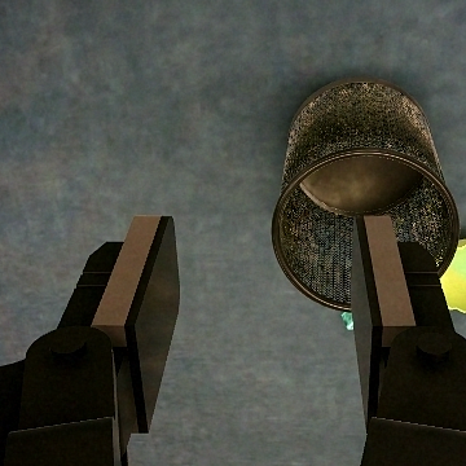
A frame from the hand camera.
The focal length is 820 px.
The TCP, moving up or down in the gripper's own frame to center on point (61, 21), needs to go 3.7 cm down.
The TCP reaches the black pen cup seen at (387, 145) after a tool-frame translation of 4.7 cm right, 6.8 cm down and 20.9 cm forward.
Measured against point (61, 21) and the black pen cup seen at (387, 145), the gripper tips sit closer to the black pen cup seen at (387, 145).
